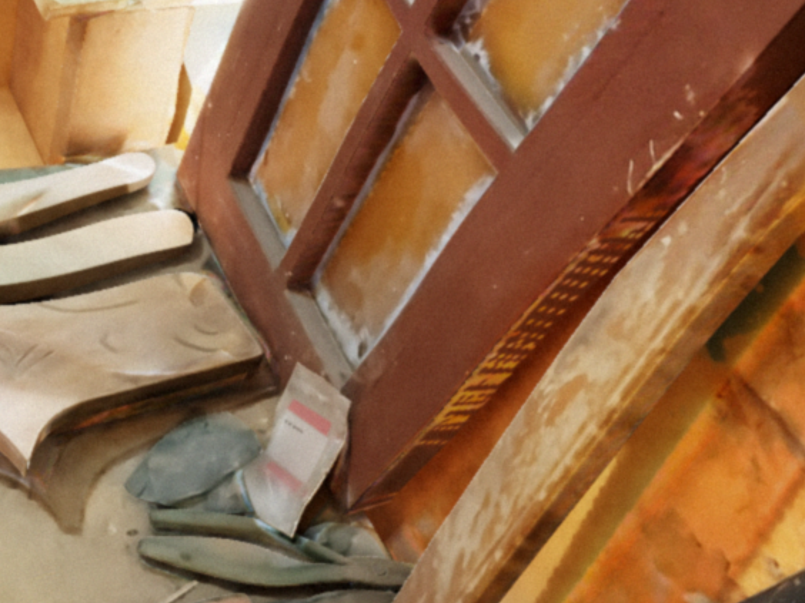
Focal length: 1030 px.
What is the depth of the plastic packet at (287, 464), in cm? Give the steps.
Physical size ≈ 11.4 cm
Edges: (259, 519), (330, 385)
Apparent size = √((330 − 259)² + (519 − 385)²) = 152 px
Depth = focal length × physical size ÷ apparent size = 1030 × 11.4 ÷ 152 = 77.2 cm
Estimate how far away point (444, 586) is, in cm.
64.9
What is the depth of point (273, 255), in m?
0.83
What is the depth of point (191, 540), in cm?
75.4
